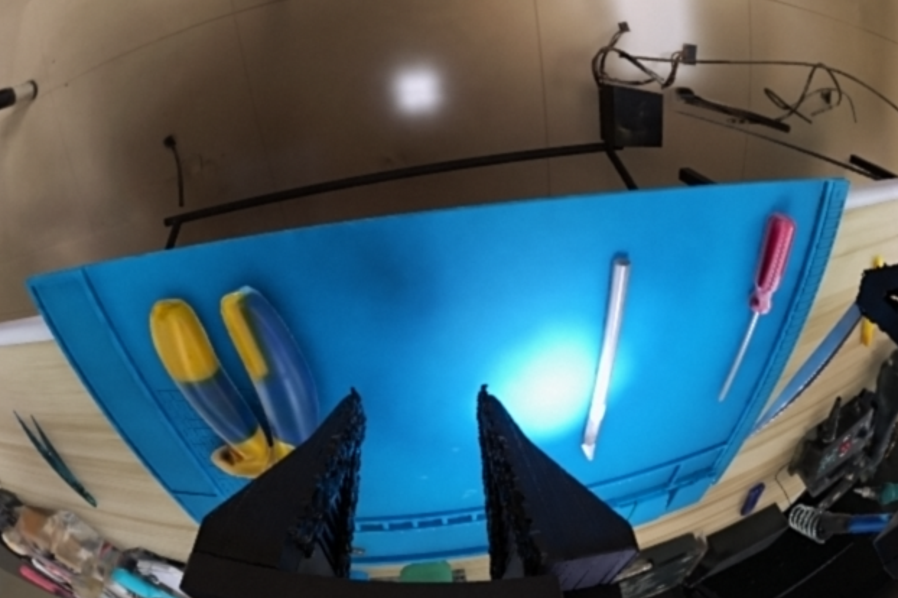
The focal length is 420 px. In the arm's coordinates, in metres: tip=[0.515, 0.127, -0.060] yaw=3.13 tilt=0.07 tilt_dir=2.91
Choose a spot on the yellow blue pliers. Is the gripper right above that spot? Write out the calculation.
Yellow blue pliers: pixel (286, 370)
Spot straight below the gripper: (415, 333)
Error right in the picture ~ -0.053 m
Error up in the picture ~ -0.004 m
Picture right, in the arm's axes = (cos(yaw), sin(yaw)) = (cos(3.13), sin(3.13)) = (-1.000, 0.012)
Picture up, in the arm's axes = (-sin(yaw), cos(yaw)) = (-0.012, -1.000)
Move = error right * picture right + error up * picture up = -0.053 * (-1.000, 0.012) + (-0.004) * (-0.012, -1.000) = (0.053, 0.003) m
Goal = tip + move = (0.515, 0.127) + (0.053, 0.003) = (0.568, 0.130) m
Length of the move = sqrt(0.053**2 + 0.003**2) = 0.053 m
Lined up (within 0.02 m)? 0.053 >= 0.02, so no
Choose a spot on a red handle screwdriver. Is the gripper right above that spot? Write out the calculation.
Red handle screwdriver: pixel (767, 285)
Spot straight below the gripper: (415, 333)
Error right in the picture ~ 0.176 m
Error up in the picture ~ 0.020 m
Picture right, in the arm's axes = (cos(yaw), sin(yaw)) = (cos(3.13), sin(3.13)) = (-1.000, 0.012)
Picture up, in the arm's axes = (-sin(yaw), cos(yaw)) = (-0.012, -1.000)
Move = error right * picture right + error up * picture up = 0.176 * (-1.000, 0.012) + 0.020 * (-0.012, -1.000) = (-0.176, -0.018) m
Goal = tip + move = (0.515, 0.127) + (-0.176, -0.018) = (0.339, 0.109) m
Length of the move = sqrt((-0.176)**2 + (-0.018)**2) = 0.177 m
Lined up (within 0.02 m)? 0.177 >= 0.02, so no
